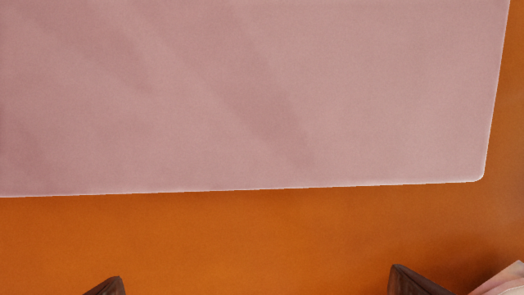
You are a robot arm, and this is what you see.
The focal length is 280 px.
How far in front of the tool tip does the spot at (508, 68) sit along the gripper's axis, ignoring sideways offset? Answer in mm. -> 73 mm
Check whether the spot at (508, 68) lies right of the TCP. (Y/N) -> Y
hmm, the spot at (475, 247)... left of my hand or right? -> right
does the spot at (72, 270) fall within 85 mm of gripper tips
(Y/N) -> N
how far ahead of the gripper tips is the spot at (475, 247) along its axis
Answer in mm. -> 63 mm
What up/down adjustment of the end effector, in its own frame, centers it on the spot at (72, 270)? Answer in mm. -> 43 mm down
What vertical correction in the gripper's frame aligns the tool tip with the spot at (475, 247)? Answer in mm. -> 37 mm down
